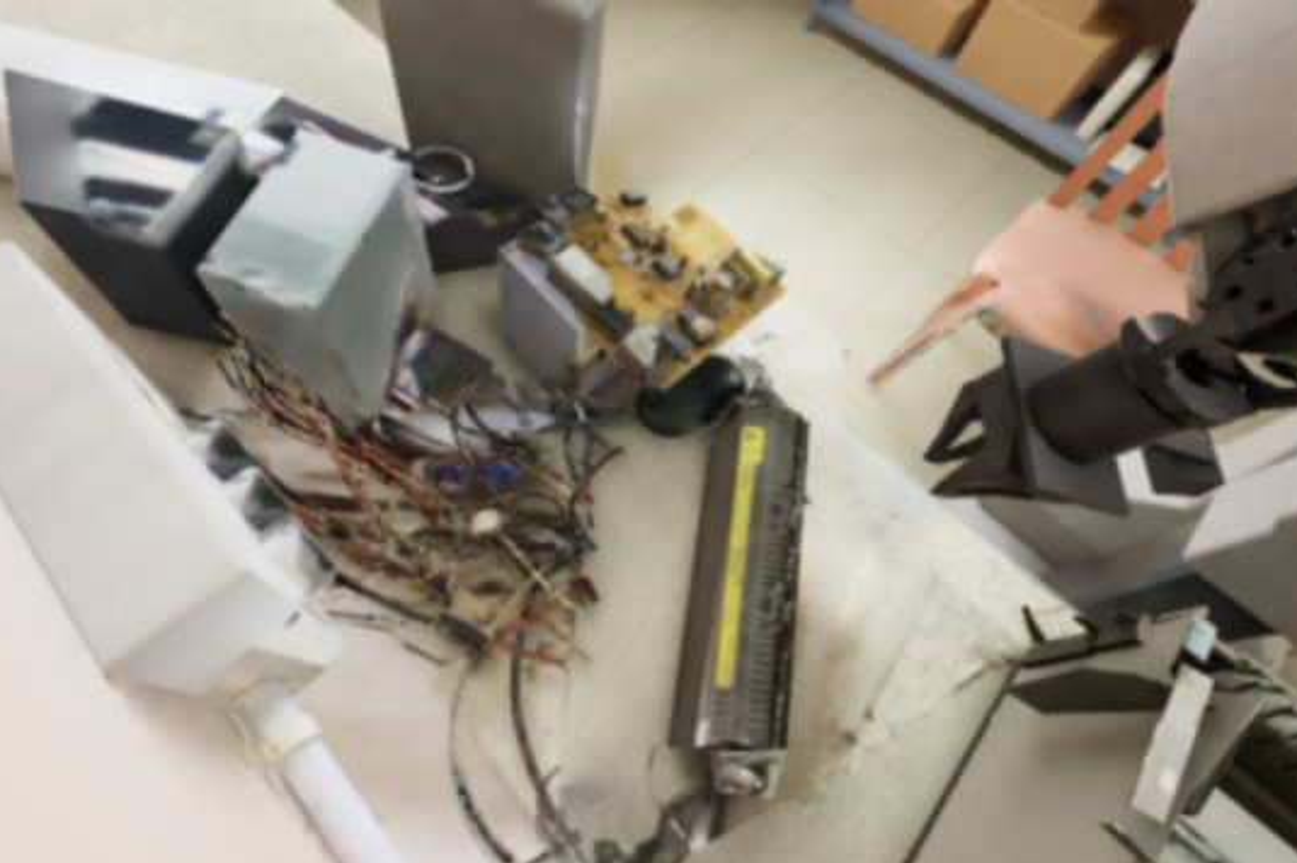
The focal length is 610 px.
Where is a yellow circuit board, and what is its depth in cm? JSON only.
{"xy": [682, 265], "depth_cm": 50.8}
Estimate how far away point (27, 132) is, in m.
0.456
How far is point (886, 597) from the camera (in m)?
0.484
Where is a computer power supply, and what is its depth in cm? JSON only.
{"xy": [311, 226], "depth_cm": 41.2}
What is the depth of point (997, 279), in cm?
122.1
